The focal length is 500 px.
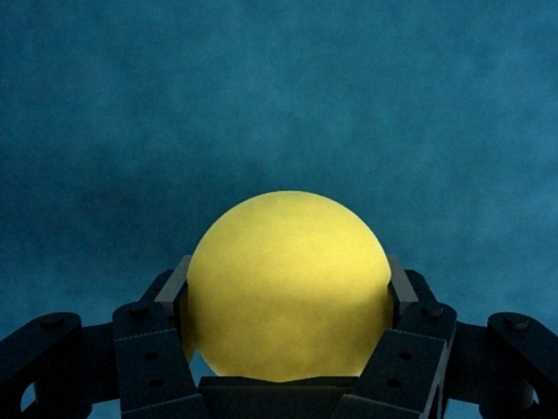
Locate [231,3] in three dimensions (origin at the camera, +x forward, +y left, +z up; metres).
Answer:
(0.205, 0.019, 0.083)

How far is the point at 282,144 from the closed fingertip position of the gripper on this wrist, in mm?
76

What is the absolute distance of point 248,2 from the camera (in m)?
0.205

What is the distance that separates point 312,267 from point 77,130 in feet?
0.479

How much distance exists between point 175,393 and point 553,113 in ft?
0.642

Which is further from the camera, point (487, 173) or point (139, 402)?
point (487, 173)

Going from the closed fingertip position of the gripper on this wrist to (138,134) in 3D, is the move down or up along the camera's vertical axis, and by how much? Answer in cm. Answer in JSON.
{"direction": "up", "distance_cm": 5.8}

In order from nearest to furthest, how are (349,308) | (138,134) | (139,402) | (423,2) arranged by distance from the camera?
(139,402) → (349,308) → (423,2) → (138,134)

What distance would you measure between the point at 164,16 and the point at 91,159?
70 millimetres

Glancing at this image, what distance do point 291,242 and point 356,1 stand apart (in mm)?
122

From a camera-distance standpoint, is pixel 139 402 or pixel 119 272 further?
pixel 119 272

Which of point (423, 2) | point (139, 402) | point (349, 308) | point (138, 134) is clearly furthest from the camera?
point (138, 134)

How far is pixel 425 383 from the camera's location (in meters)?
0.084

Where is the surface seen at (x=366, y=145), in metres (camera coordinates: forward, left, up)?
(0.217, -0.038, 0.028)

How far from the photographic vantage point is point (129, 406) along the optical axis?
0.081 meters

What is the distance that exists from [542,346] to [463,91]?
0.133m

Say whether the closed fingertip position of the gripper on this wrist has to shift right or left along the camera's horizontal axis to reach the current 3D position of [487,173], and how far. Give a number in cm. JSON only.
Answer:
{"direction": "right", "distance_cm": 8.8}

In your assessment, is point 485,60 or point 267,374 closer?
point 267,374

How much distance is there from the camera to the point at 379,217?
22.5 cm

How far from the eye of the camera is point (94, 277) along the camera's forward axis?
0.242 metres

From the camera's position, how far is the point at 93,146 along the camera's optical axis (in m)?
0.225

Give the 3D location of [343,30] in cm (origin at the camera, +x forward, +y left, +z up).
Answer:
(20.5, -2.7, 7.3)

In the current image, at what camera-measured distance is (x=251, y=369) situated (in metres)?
0.127

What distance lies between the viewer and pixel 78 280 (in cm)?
24.3

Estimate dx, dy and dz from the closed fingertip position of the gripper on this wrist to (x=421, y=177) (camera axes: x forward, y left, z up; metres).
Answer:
(0.054, -0.059, 0.039)

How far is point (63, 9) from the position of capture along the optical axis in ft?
0.692

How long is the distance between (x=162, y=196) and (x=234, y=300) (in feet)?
0.378
